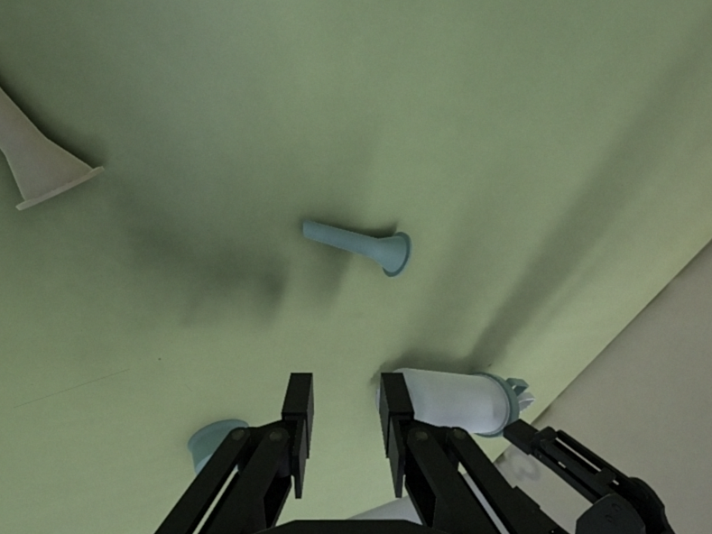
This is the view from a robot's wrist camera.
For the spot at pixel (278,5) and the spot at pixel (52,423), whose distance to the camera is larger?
the spot at pixel (52,423)

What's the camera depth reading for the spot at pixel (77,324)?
~0.113 m

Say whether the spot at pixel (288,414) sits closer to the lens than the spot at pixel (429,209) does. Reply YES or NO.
YES

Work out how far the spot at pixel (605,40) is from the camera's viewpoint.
~0.148 m

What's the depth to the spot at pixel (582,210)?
~0.218 m

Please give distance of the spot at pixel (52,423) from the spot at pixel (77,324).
~0.058 m

